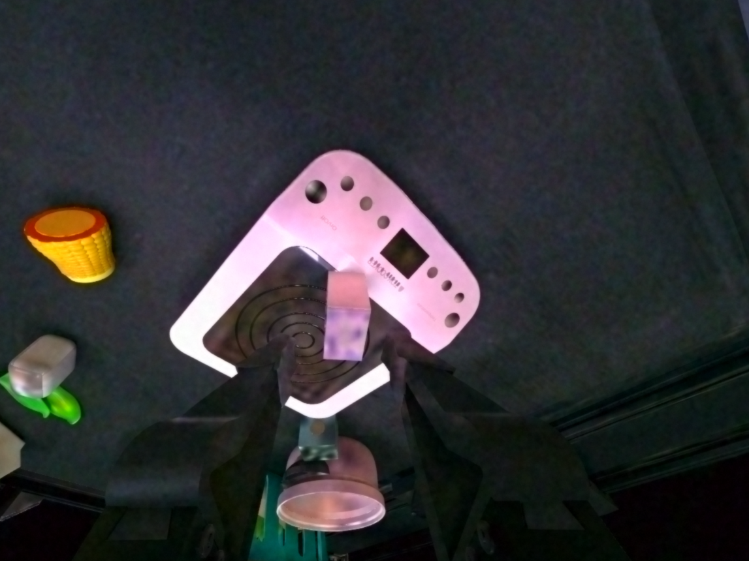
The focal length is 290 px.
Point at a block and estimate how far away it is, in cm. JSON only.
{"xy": [337, 342], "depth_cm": 15.3}
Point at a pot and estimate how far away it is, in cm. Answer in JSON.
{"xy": [337, 498], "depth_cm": 36.9}
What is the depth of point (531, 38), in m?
0.138
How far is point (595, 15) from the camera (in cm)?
13.3
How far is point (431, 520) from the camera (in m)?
0.088
